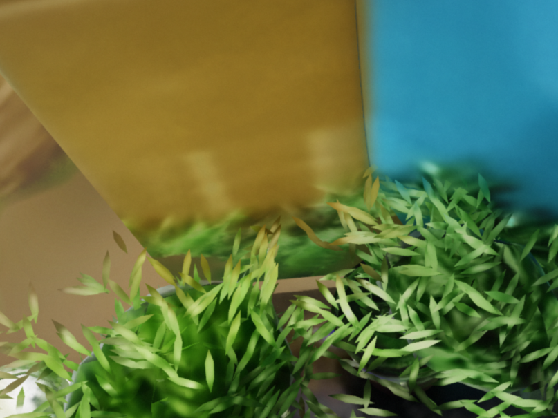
| pixel [491, 220] camera distance | 14 inches. |
| pixel [258, 296] camera distance | 14 inches. |
| the green plant located at [209, 346] camera distance | 14 inches. |
| pixel [198, 258] camera distance | 20 inches. |
| pixel [53, 130] camera distance | 14 inches. |
| pixel [332, 253] camera distance | 20 inches. |
